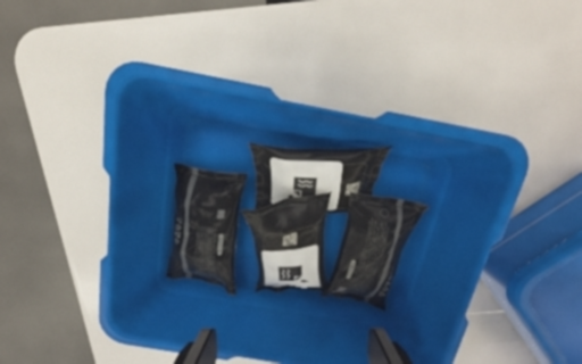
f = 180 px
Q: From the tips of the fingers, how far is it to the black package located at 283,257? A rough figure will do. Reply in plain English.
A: Right now, the black package located at 283,257 is 8 centimeters from the gripper tips.
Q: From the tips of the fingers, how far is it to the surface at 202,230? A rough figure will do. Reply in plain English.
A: Right now, the surface at 202,230 is 13 centimeters from the gripper tips.
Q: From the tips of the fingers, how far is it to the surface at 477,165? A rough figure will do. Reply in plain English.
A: Right now, the surface at 477,165 is 20 centimeters from the gripper tips.
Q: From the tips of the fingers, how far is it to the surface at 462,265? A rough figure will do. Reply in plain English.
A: Right now, the surface at 462,265 is 16 centimeters from the gripper tips.
